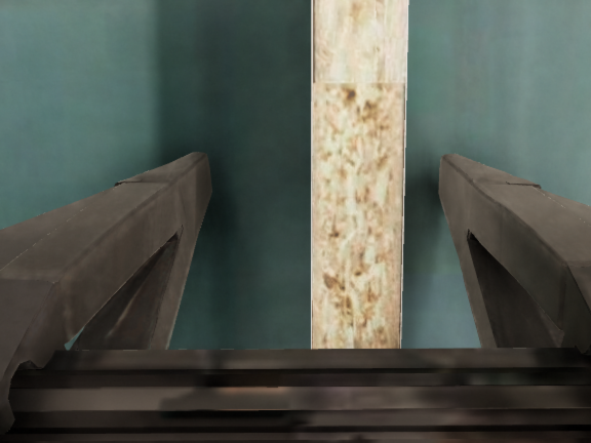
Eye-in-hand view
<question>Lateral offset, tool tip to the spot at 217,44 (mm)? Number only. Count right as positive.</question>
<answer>-27</answer>
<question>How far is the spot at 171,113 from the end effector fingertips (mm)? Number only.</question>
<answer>41</answer>
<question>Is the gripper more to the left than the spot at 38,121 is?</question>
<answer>No</answer>
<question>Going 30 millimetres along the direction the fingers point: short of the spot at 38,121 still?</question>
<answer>No</answer>
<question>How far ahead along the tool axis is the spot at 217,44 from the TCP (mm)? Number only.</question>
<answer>21</answer>
